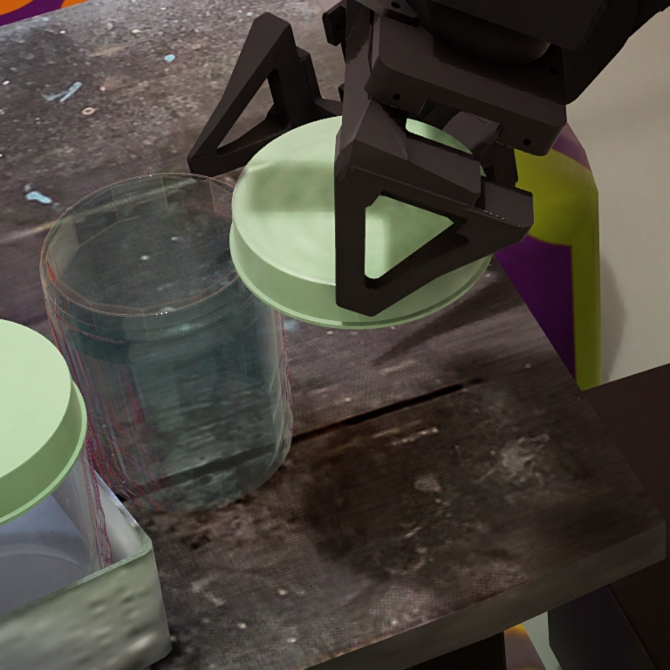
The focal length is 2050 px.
> How far off is the point at (62, 463) from whoever took this picture? I need it in centimetres.
71.8 centimetres
> Where along the depth axis is the point at (496, 21), counting from the camera? I need it in centimetres.
63.9 centimetres
> Can you tell if the point at (436, 182) is closer to the camera than the point at (92, 594)?
yep
> How far does the point at (465, 6) lie from the point of view of this shot? I need it in centimetres.
63.6 centimetres
> From where this photo was taken, how far away is the point at (428, 280)? I need it in centimetres.
69.2 centimetres
> Camera distance of the point at (633, 10)? I need it in centimetres.
94.6 centimetres
